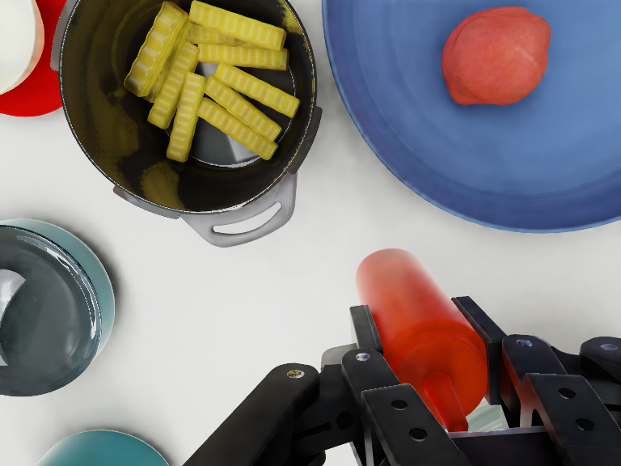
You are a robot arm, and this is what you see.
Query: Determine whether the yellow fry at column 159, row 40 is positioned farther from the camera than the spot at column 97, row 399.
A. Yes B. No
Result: B
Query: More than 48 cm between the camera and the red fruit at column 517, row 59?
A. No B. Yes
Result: A
